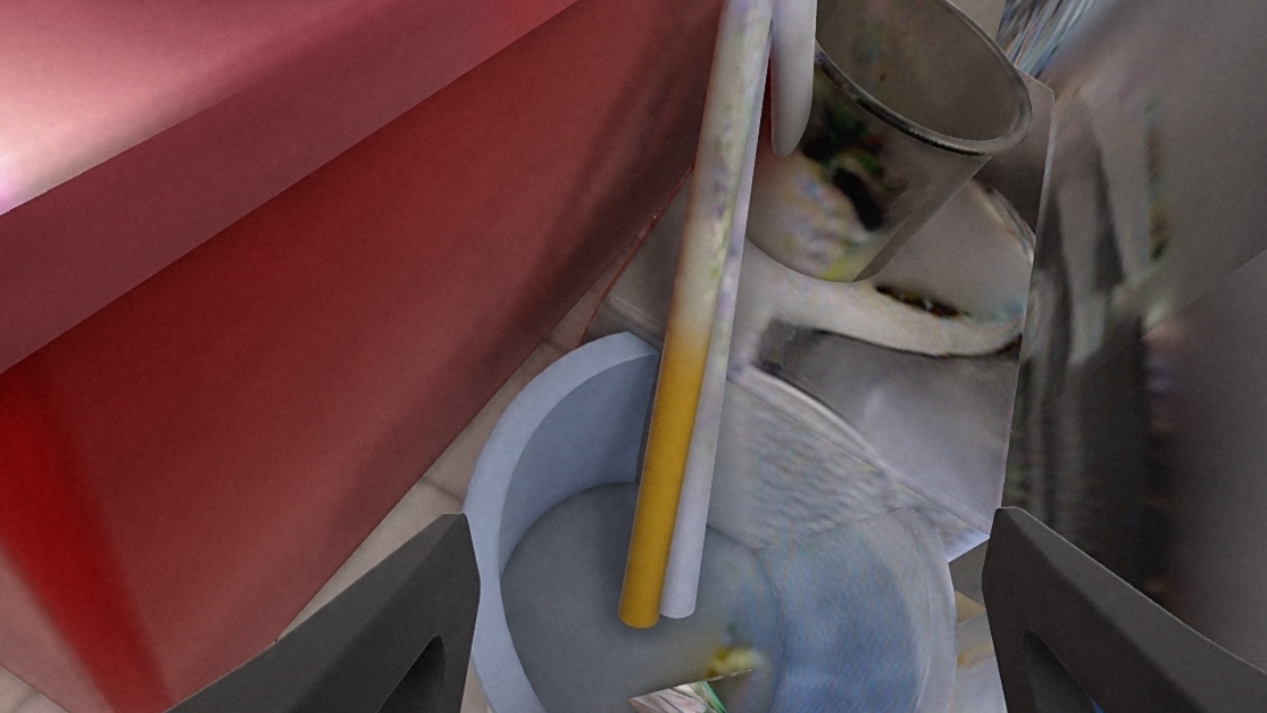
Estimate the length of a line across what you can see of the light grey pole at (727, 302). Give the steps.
Actual span: about 37.3 cm
Edge pixels: (675, 618), (770, 47)
Apparent span = sqrt((770 - 675)^2 + (618 - 47)^2) = 579 px
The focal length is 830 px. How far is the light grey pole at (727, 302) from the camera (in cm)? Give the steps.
Distance = focal length * actual span / apparent span = 830 * 37.3 / 579 = 53.5 cm
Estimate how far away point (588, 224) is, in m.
0.702
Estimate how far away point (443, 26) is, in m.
0.257
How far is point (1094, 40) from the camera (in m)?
1.106
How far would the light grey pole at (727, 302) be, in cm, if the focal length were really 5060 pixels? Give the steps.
Distance = focal length * actual span / apparent span = 5060 * 37.3 / 579 = 326.0 cm
